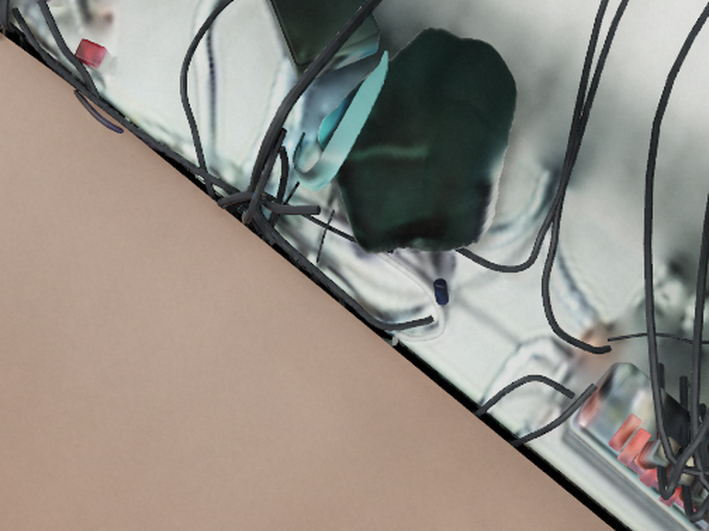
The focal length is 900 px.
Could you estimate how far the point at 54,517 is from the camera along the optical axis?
0.525m

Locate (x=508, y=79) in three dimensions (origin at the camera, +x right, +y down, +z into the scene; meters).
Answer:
(0.090, -0.109, 0.532)

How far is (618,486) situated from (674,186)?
0.600 ft

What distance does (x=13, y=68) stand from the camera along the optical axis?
55.1 centimetres

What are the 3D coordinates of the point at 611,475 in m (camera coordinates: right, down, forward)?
(0.150, 0.124, 0.538)

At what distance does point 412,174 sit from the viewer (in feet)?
1.702

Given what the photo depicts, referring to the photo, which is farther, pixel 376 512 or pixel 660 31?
pixel 660 31

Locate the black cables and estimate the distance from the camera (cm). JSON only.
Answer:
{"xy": [270, 165], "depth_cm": 48.8}

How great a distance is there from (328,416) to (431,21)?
251 millimetres

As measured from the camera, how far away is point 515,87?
0.536m

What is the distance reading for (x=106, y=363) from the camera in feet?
1.753

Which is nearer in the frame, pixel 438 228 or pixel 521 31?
pixel 438 228

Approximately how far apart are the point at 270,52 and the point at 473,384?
239 mm

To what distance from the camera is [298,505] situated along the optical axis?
528 mm

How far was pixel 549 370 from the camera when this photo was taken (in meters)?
0.543

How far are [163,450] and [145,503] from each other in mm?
33

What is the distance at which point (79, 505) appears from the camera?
526mm
